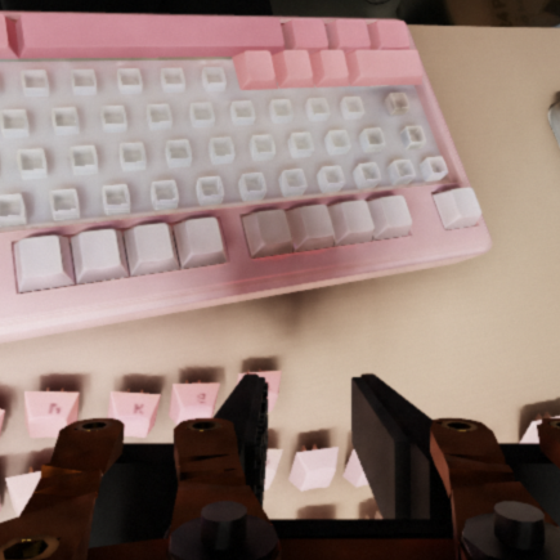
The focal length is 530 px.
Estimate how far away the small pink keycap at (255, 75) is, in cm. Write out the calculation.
True size ≈ 1.8 cm
Endpoints: (250, 50), (258, 89)
Size in pixels = √((258 − 250)² + (89 − 50)²) = 40 px
Distance = focal length × true size / size in pixels = 530 × 1.8 / 40 = 23.9 cm
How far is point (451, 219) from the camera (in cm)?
24.2
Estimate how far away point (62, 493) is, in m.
0.069
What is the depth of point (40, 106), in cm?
21.8
